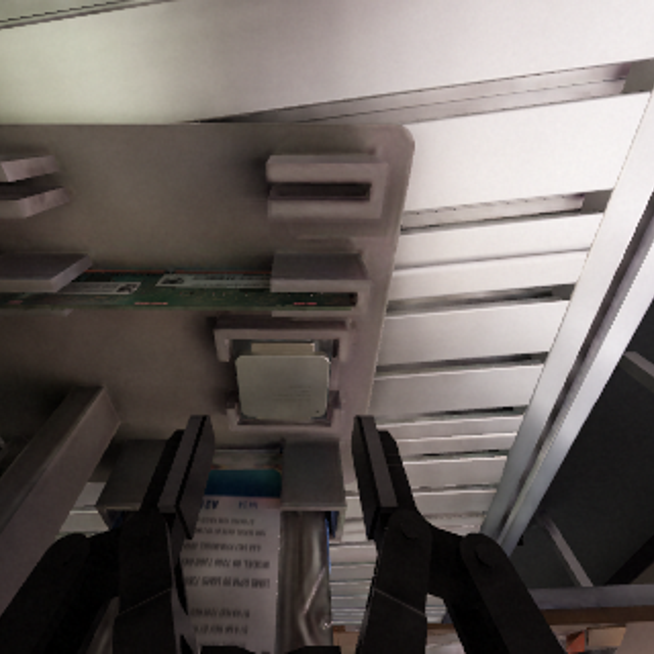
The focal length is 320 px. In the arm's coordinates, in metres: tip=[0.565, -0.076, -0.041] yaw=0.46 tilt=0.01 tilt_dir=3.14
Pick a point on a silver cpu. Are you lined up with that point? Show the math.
Silver cpu: at (274, 385)
Where the gripper would land: (284, 390)
Offset right in the image ≈ -0.005 m
Offset up in the image ≈ 0.004 m
Image right, in the arm's axes = (cos(yaw), sin(yaw)) = (cos(0.46), sin(0.46)) = (0.896, 0.444)
Image up, in the arm's axes = (-sin(yaw), cos(yaw)) = (-0.444, 0.896)
Move = offset right × image right + offset up × image up = -0.005 × (0.896, 0.444) + 0.004 × (-0.444, 0.896) = (-0.006, 0.001) m
Goal = tip + move = (0.565, -0.076) + (-0.006, 0.001) = (0.559, -0.075) m
Length of the move = √((-0.006)² + 0.001²) = 0.006 m
Lined up (within 0.02 m)? 0.006 < 0.02, so yes
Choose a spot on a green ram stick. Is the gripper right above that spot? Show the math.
Green ram stick: at (99, 285)
Where the gripper would land: (284, 390)
Offset right in the image ≈ -0.070 m
Offset up in the image ≈ 0.055 m
Image right, in the arm's axes = (cos(yaw), sin(yaw)) = (cos(0.46), sin(0.46)) = (0.896, 0.444)
Image up, in the arm's axes = (-sin(yaw), cos(yaw)) = (-0.444, 0.896)
Move = offset right × image right + offset up × image up = -0.070 × (0.896, 0.444) + 0.055 × (-0.444, 0.896) = (-0.087, 0.018) m
Goal = tip + move = (0.565, -0.076) + (-0.087, 0.018) = (0.478, -0.058) m
Length of the move = √((-0.087)² + 0.018²) = 0.089 m
Lined up (within 0.02 m)? 0.089 ≥ 0.02, so no
